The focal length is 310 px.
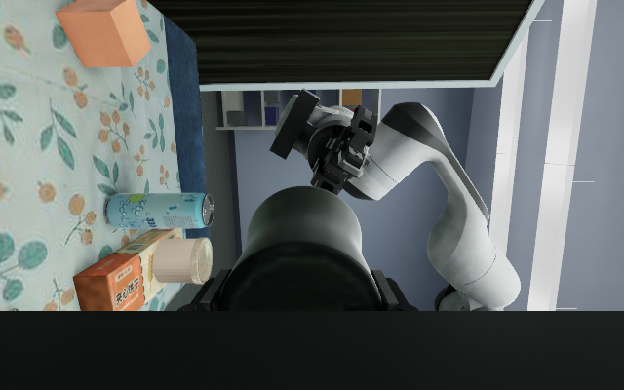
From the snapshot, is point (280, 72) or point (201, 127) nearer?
point (201, 127)

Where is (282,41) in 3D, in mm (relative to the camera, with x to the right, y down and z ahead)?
(-95, -489, 988)

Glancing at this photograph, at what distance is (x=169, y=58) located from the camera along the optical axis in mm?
684

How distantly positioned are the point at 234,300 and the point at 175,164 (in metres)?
0.629

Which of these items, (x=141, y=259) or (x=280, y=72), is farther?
(x=280, y=72)

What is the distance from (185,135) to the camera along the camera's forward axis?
0.772m

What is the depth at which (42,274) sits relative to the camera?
0.355m

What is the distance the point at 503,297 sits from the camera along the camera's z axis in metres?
0.556

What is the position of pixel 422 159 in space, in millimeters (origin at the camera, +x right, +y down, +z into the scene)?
(176, -57, 494)

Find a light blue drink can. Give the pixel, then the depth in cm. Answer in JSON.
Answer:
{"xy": [161, 207], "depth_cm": 45.8}

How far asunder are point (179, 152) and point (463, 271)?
653 mm

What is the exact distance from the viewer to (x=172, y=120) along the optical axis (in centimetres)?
69.0

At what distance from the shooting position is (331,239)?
15.5 cm

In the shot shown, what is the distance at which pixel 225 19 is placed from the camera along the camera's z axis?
0.931 metres

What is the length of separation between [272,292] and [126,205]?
40.2 centimetres

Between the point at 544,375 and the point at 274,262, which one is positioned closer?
the point at 544,375

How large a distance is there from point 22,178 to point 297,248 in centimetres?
35.8

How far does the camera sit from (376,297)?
15.0 cm

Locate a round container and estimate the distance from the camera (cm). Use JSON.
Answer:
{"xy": [169, 257], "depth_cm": 51.5}

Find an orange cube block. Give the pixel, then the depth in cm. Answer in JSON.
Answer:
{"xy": [84, 23], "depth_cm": 38.2}
